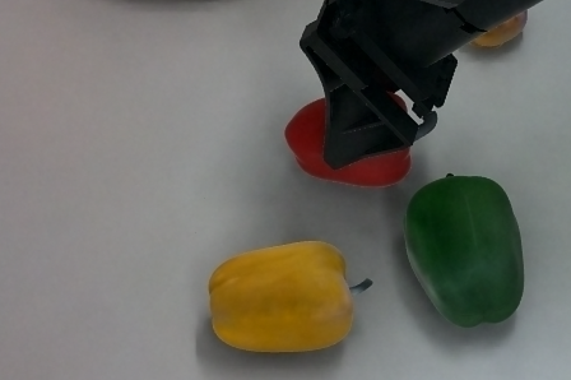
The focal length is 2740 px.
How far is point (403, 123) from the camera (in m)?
1.753
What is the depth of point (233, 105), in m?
1.882
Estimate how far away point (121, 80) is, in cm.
188.6
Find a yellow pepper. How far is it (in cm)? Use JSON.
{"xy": [272, 297], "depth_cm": 171.8}
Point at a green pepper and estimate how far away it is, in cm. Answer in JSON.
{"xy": [482, 282], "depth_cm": 175.2}
